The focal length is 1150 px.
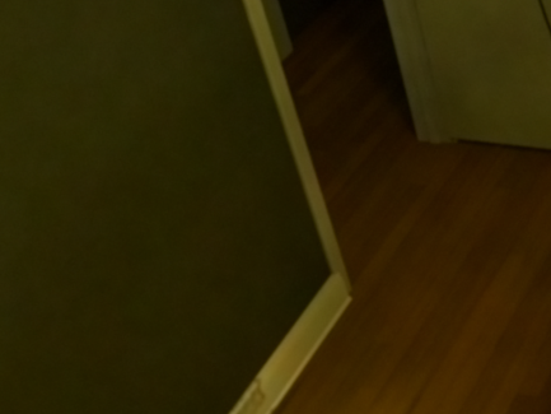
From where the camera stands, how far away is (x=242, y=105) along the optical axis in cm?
275.1

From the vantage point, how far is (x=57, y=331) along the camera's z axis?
7.497ft

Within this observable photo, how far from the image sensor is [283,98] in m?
2.869

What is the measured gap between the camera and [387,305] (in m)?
3.102

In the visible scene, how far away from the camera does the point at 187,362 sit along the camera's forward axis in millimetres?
2626

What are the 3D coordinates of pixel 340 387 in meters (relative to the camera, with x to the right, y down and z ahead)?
(0.162, 0.455, 2.871)

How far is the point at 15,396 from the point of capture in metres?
2.202

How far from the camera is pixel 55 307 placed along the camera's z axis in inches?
89.64

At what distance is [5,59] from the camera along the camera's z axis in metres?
2.150

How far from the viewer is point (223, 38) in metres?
2.678

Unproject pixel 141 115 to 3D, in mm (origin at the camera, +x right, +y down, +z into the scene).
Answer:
(-274, -188, 2459)

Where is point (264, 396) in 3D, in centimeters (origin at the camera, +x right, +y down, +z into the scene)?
(-2.9, 47.1, 284.9)
